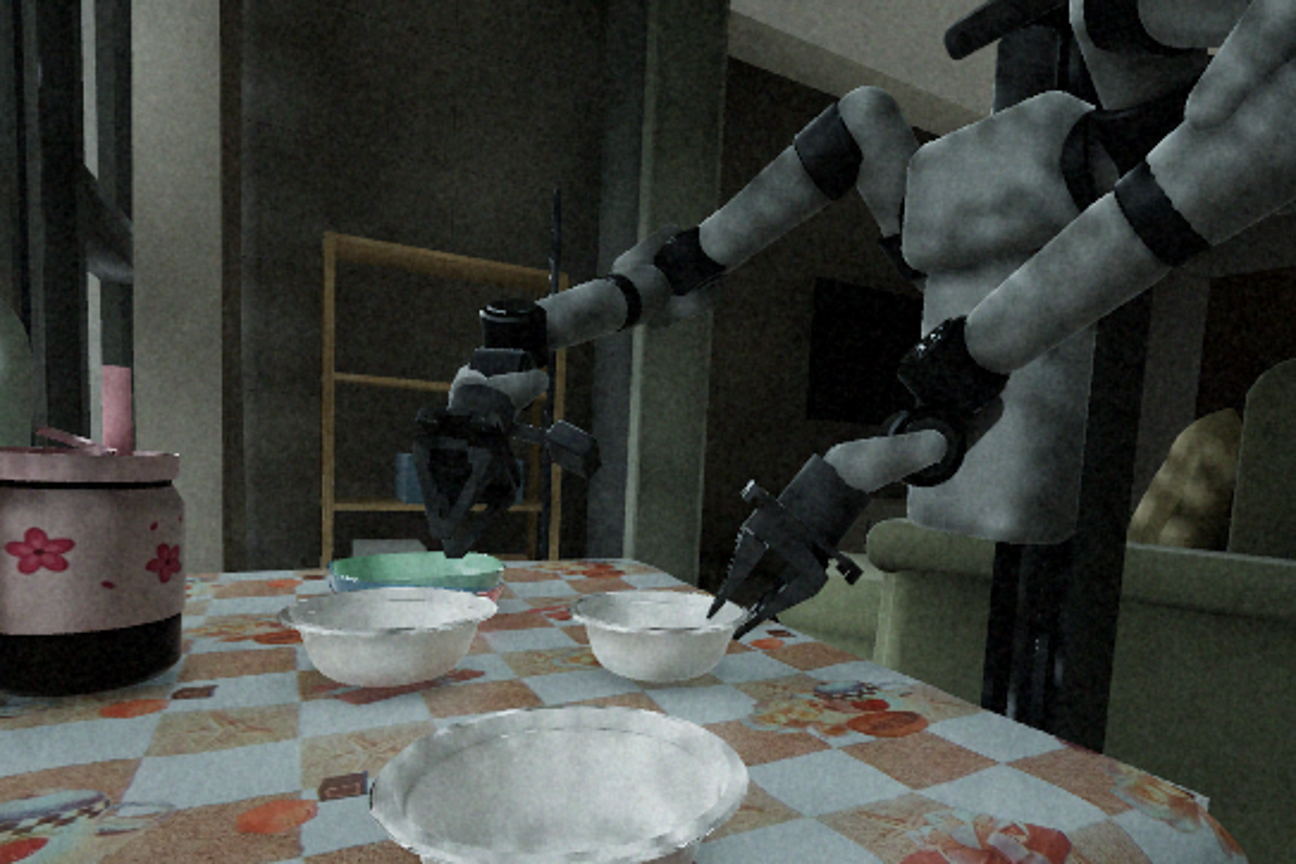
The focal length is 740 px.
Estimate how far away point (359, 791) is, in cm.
35.0
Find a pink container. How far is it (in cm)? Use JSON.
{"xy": [48, 631], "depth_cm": 42.4}
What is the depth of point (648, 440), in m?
2.463
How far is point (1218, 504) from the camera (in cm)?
130.3
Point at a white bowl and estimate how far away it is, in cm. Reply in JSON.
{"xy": [621, 619], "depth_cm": 59.9}
